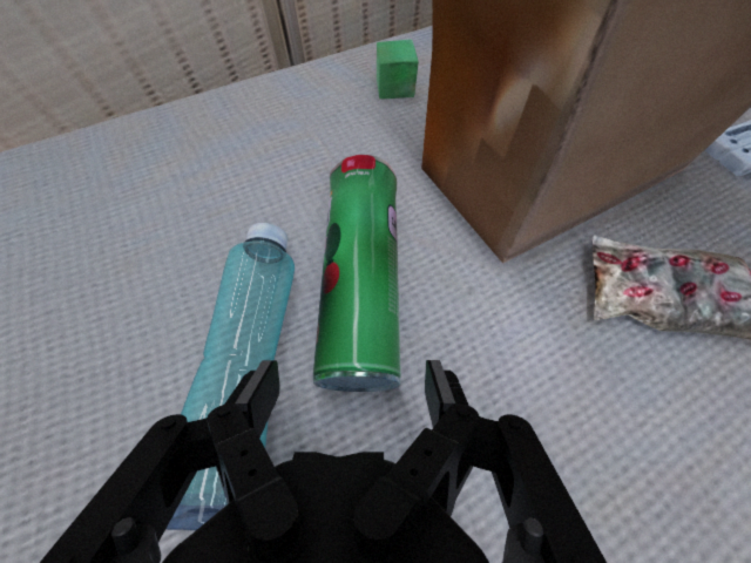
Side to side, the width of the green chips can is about sixty-three millimetres.
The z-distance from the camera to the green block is four hundred twenty-three millimetres.
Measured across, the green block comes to fifty-four millimetres.
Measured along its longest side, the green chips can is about two hundred thirteen millimetres.
